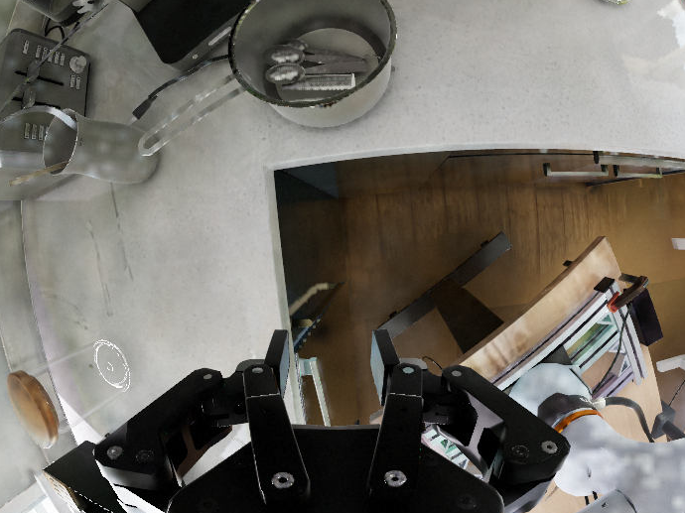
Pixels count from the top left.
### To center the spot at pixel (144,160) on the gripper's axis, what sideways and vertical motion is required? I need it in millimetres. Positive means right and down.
-251, -128

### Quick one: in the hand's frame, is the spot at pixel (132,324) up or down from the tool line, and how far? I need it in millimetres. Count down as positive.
129

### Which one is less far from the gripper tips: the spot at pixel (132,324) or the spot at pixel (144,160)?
spot at pixel (144,160)

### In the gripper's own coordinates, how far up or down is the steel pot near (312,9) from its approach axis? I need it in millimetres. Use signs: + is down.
-312

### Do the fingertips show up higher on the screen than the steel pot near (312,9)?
no

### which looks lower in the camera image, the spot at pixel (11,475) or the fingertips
the spot at pixel (11,475)

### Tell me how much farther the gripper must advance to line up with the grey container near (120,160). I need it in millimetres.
220

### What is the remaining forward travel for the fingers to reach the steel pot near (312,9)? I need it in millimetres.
233

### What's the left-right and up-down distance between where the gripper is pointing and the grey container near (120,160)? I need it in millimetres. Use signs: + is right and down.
-264, -128

